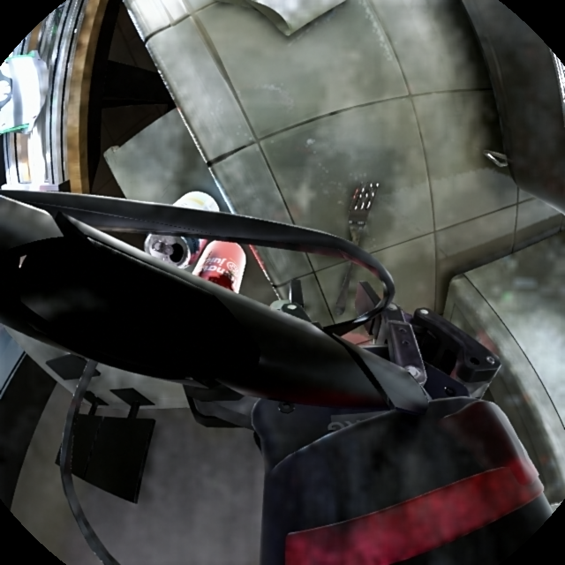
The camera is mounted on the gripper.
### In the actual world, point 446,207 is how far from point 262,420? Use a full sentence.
The Euclidean distance from point 446,207 to point 262,420 measures 28.1cm.

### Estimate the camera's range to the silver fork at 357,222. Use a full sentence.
The depth at the silver fork at 357,222 is 24.0cm.

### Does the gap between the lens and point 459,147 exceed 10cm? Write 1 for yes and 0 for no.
1

